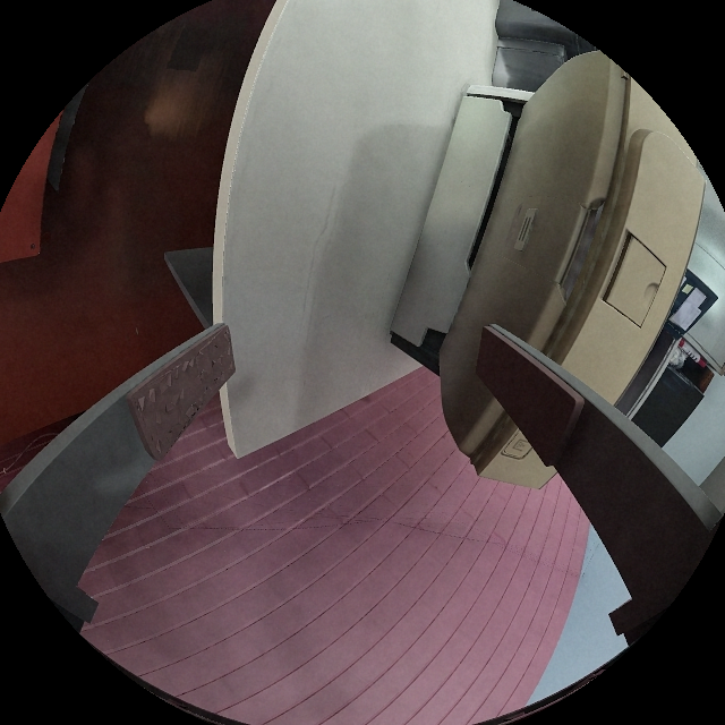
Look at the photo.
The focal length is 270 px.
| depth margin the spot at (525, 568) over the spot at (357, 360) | 9 inches |
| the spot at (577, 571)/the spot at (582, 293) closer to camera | The spot at (582, 293) |
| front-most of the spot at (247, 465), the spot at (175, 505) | The spot at (175, 505) |
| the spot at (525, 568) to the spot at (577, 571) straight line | 11 inches |
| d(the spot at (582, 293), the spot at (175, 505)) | 34 inches |
